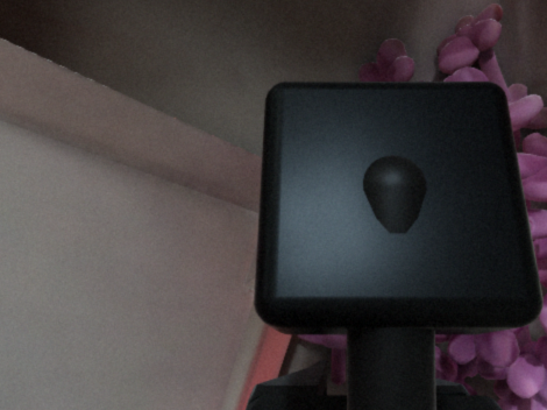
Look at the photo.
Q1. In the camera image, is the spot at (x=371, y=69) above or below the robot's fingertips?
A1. In the camera image, the spot at (x=371, y=69) is above the robot's fingertips.

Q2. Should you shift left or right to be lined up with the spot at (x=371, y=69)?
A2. It's right for the spot at (x=371, y=69).

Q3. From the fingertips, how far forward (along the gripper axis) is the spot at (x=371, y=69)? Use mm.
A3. About 15 mm.

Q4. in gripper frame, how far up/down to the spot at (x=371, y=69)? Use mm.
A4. You'd move 145 mm up.

